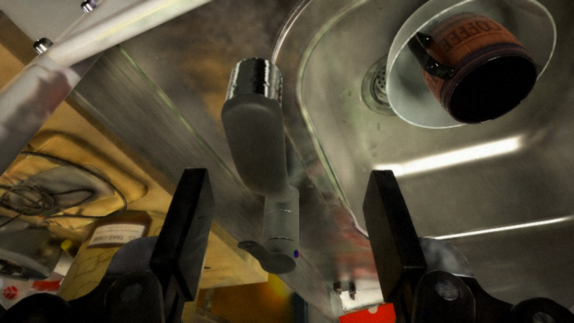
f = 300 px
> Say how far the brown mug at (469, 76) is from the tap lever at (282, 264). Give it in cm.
Somewhere around 33.9cm.
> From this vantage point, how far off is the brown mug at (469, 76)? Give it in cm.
Approximately 39.3cm.
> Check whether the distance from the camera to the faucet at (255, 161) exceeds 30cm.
No
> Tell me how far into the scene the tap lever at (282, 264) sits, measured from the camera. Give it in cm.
Its depth is about 31.1cm.
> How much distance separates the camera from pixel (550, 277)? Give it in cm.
Looks like 59.9cm.
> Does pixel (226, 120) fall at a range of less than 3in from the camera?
No
